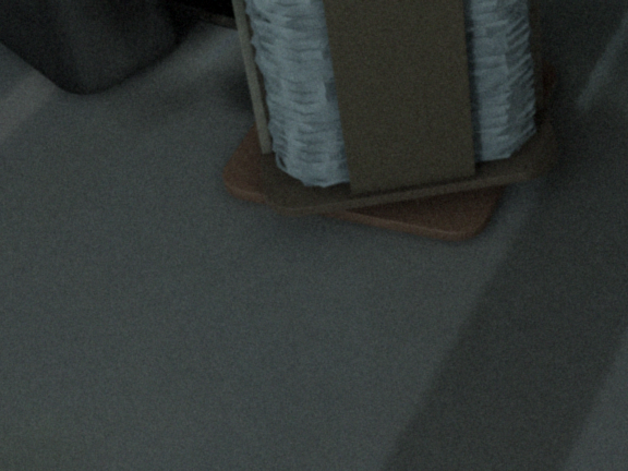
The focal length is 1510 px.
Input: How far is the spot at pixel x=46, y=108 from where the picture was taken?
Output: 130.4 cm or so.
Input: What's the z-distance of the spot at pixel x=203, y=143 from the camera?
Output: The camera is 124.5 cm from the spot at pixel x=203, y=143.
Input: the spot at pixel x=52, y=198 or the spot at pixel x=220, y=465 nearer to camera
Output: the spot at pixel x=220, y=465
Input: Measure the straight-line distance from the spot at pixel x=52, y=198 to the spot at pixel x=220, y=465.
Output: Close to 31.7 cm.
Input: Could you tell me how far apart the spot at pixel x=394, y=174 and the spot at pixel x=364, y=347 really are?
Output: About 13.6 cm.
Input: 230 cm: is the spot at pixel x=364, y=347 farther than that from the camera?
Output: No
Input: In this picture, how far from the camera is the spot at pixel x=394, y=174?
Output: It's about 111.5 cm away.
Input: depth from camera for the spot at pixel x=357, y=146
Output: Roughly 109.3 cm from the viewpoint.
